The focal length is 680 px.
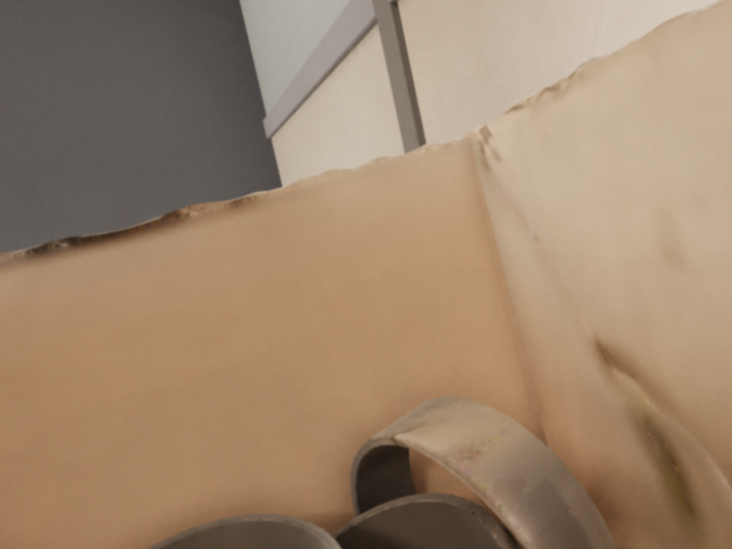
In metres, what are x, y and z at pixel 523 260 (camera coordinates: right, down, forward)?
(0.055, -0.005, 0.234)

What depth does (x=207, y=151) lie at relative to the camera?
6.962ft

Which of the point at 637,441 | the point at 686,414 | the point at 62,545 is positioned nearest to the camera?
the point at 686,414

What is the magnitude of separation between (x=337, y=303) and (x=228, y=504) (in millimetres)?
77

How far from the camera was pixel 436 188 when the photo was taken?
0.241 m

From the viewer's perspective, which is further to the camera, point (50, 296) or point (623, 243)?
point (50, 296)

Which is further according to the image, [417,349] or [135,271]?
[417,349]

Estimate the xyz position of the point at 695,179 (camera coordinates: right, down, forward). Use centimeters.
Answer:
(7.2, -2.1, 14.6)

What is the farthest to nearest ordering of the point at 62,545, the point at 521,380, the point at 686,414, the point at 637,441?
the point at 521,380 → the point at 62,545 → the point at 637,441 → the point at 686,414

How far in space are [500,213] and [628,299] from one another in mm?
67

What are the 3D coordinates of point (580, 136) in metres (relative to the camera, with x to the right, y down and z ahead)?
(0.059, -0.038, 0.186)

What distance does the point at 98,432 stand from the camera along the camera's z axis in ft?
0.723

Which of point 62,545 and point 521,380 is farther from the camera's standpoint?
point 521,380

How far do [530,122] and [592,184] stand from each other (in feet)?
0.118

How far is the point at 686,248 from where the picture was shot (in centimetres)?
15.4

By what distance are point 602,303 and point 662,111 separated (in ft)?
0.209

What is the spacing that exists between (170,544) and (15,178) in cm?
204.8

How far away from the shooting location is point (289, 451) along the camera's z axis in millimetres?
235

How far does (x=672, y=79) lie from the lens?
14.6 centimetres

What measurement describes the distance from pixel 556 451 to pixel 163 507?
0.454 feet

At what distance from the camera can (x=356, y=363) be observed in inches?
9.49

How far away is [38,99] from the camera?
1.992 m

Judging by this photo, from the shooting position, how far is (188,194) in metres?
2.112
